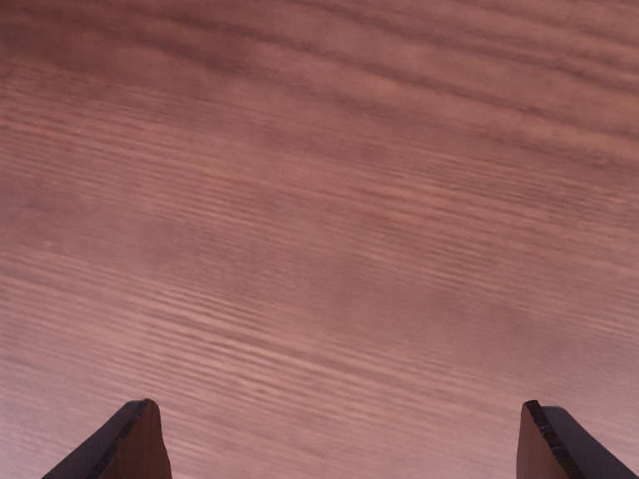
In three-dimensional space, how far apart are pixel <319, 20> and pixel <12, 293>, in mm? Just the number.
119
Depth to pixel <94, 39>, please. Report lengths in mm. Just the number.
209
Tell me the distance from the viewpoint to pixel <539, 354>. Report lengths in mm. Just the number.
197
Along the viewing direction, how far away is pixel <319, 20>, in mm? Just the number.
197
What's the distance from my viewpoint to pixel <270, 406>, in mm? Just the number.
212
